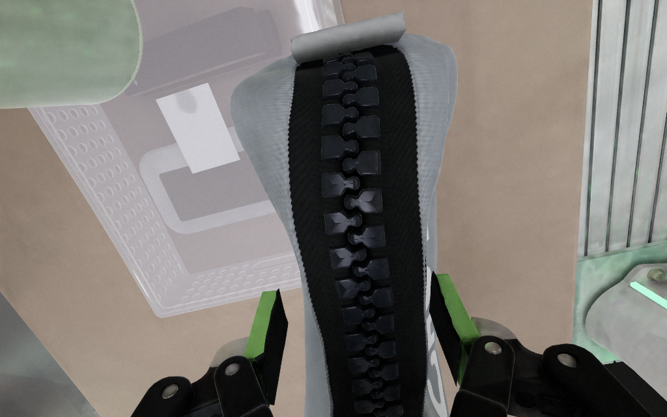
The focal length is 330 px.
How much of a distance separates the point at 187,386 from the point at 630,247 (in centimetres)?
62.2

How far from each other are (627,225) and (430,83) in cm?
57.0

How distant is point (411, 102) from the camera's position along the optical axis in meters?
0.081

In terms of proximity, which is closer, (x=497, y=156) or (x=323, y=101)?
(x=323, y=101)

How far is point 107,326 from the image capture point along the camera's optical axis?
372 mm

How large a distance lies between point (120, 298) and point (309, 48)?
1.240 ft

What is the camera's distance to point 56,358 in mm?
392

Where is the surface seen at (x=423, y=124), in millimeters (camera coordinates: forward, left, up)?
(78, -21, 20)

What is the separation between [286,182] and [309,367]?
0.126 m

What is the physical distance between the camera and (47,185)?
304 mm

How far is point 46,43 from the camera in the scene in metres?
0.132

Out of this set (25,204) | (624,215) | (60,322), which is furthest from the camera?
(624,215)

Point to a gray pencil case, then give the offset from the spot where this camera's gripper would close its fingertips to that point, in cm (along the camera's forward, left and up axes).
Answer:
(311, 143), offset (-7.5, 1.6, 5.5)

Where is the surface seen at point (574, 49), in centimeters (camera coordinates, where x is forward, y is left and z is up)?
(25.7, -19.0, 12.5)

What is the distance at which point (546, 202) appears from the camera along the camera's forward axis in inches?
12.16

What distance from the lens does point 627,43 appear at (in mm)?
383

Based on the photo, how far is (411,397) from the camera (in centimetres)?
10.0

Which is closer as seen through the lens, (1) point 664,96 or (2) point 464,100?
(2) point 464,100
